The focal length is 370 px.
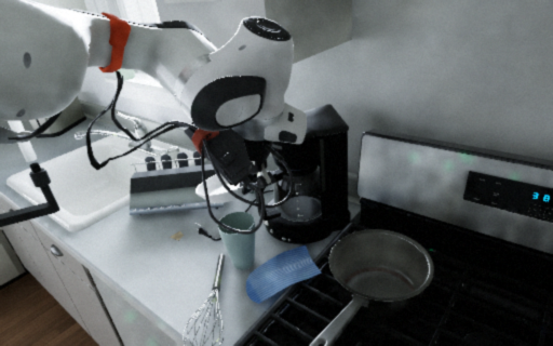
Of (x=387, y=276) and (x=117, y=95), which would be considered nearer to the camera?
(x=117, y=95)

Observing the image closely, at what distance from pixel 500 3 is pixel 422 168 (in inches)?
13.73

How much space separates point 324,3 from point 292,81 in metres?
0.325

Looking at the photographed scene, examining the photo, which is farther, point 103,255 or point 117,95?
point 103,255

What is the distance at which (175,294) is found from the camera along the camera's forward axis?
2.847 ft

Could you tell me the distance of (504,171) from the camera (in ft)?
2.359

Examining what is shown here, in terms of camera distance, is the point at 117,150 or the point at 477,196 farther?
the point at 117,150

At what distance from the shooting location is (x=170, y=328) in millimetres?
789

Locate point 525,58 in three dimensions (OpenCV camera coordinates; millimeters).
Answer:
(485, -222, 717)

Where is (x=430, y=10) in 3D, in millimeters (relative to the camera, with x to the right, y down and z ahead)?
(328, -347, 785)

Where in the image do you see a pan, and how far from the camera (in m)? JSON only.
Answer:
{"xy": [379, 285], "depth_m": 0.779}

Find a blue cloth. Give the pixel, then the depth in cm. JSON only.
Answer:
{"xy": [278, 270], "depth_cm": 86.6}

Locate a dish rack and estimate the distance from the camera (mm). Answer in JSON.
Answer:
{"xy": [172, 189], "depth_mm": 1132}

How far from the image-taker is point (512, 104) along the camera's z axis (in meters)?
0.765

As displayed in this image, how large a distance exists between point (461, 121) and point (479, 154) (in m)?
0.132

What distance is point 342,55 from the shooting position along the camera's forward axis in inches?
37.86

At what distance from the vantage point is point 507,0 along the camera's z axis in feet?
2.281

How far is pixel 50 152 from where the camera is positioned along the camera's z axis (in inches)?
67.38

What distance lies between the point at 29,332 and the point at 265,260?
175.1 cm

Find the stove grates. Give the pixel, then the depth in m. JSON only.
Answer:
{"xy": [430, 304], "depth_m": 0.734}

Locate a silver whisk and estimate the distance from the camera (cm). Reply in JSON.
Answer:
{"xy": [218, 271], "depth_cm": 88.5}

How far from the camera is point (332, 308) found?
32.53 inches
